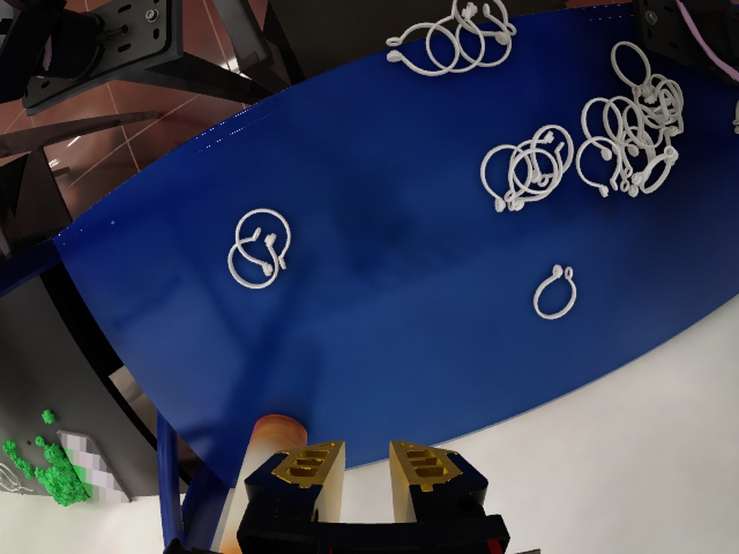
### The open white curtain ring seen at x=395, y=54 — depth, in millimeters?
228

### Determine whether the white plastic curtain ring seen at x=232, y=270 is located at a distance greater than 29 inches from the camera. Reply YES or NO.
NO

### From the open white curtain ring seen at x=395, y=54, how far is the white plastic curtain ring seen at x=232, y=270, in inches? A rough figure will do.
9

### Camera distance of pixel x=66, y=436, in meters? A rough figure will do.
0.40

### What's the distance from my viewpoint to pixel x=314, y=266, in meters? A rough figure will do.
0.30

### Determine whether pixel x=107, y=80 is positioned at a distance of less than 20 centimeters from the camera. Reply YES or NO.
NO

